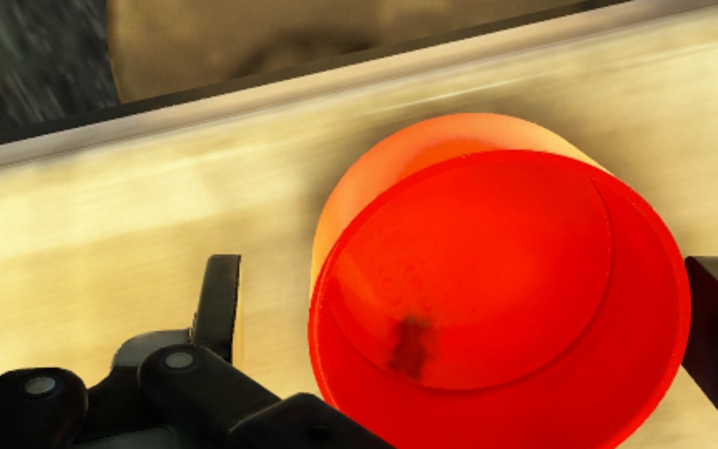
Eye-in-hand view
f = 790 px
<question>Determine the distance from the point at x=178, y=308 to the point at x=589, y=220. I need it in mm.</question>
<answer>98 millimetres</answer>
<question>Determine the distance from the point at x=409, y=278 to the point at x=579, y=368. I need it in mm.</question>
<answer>43 millimetres</answer>
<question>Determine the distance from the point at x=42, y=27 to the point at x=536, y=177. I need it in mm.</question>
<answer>1083 millimetres</answer>
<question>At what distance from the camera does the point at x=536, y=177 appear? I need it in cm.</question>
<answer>17.9 centimetres</answer>
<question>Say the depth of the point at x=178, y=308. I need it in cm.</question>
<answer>18.9 centimetres</answer>
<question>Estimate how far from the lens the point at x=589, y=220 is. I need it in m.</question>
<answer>0.183 metres</answer>
